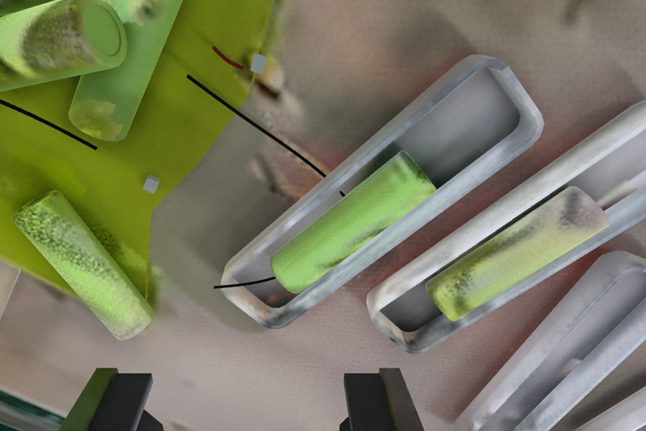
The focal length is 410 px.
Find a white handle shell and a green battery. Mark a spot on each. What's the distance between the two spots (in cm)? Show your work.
White handle shell: at (543, 384), depth ≈ 16.3 cm
Green battery: at (104, 281), depth ≈ 12.7 cm
Gap across the image ≈ 16.7 cm
Depth gap = 16.3 − 12.7 = 3.6 cm
Distance = √(gap across the image² + depth gap²) = √(16.7² + 3.6²) = 17.1 cm
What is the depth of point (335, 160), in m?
0.12
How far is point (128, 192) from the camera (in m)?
0.13
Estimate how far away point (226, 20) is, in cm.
10.4
